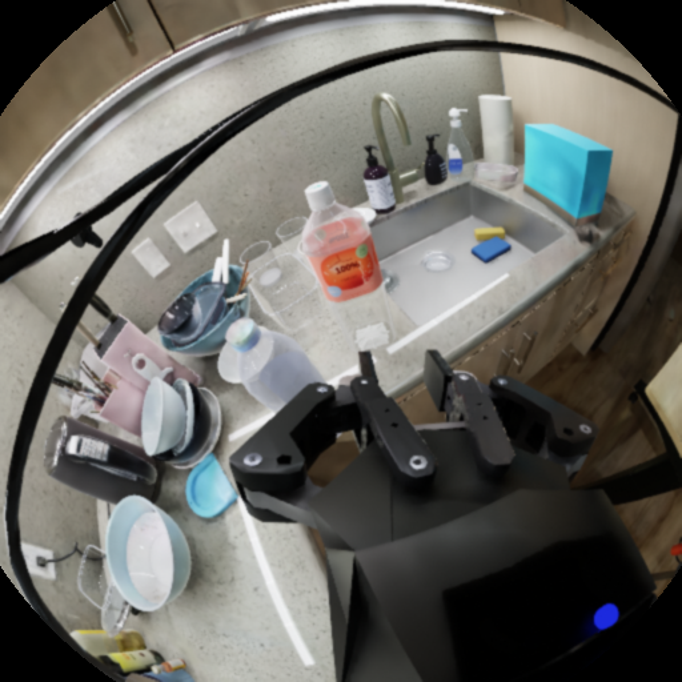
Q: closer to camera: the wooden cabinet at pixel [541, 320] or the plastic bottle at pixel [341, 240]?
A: plastic bottle
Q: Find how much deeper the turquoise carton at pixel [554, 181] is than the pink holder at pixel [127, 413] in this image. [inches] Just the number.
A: 3.0
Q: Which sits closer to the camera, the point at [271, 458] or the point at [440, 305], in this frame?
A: point at [271, 458]
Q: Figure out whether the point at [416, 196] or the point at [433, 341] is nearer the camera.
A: point at [433, 341]
